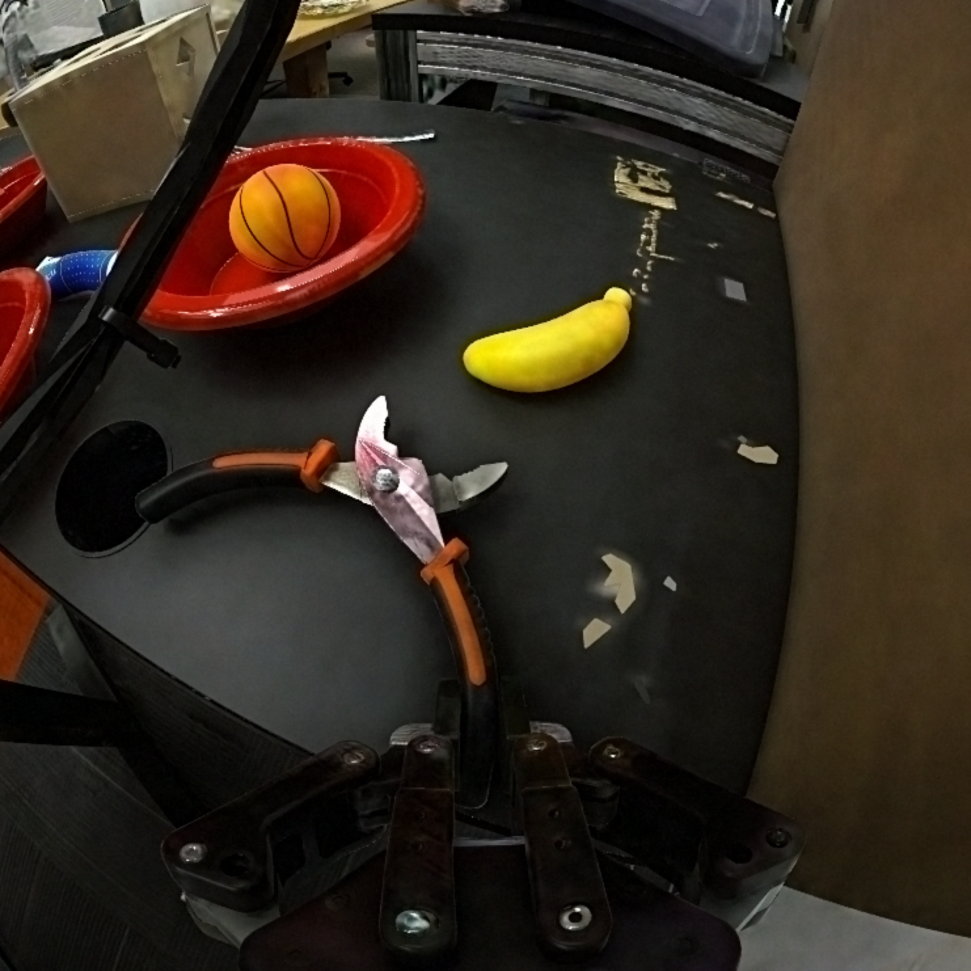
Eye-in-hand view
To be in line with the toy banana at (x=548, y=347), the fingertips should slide 0.031 m right.
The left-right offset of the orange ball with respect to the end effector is 0.098 m left.
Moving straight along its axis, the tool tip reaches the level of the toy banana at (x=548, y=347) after 0.061 m.
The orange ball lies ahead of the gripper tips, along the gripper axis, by 0.086 m.
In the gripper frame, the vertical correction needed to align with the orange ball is 0.187 m up.
